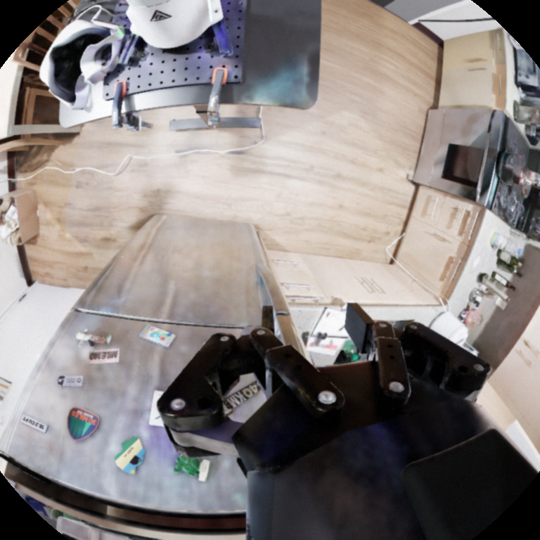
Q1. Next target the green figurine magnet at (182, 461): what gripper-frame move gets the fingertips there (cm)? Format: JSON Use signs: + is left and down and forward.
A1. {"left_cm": 17.8, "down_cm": 31.5, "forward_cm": 4.8}

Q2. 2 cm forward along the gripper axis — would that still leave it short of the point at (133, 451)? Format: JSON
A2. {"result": true}

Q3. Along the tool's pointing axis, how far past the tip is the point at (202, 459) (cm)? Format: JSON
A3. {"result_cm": 6.9}

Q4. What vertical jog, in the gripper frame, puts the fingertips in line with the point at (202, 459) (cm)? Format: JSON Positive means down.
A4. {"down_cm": 33.2}

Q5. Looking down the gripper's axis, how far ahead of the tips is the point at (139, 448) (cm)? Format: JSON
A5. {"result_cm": 5.4}

